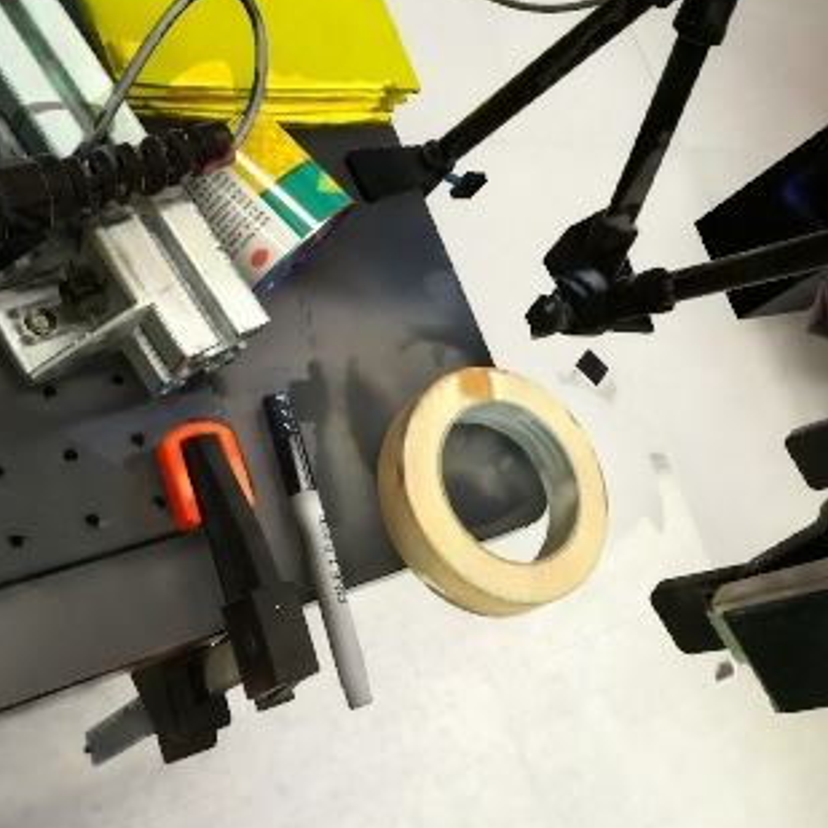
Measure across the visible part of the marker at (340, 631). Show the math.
Physical size ≈ 8.7 cm
Edge pixels: (302, 493), (361, 707)
Apparent size = √((361 − 302)² + (707 − 493)²) = 222 px
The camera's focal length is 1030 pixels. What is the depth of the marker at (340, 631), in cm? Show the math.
Depth = focal length × physical size ÷ apparent size = 1030 × 8.7 ÷ 222 = 40.4 cm
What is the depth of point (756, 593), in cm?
23.6
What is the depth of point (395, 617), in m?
1.233
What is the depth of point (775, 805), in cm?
145.5
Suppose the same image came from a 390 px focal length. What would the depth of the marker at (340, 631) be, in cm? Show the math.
Depth = focal length × physical size ÷ apparent size = 390 × 8.7 ÷ 222 = 15.3 cm
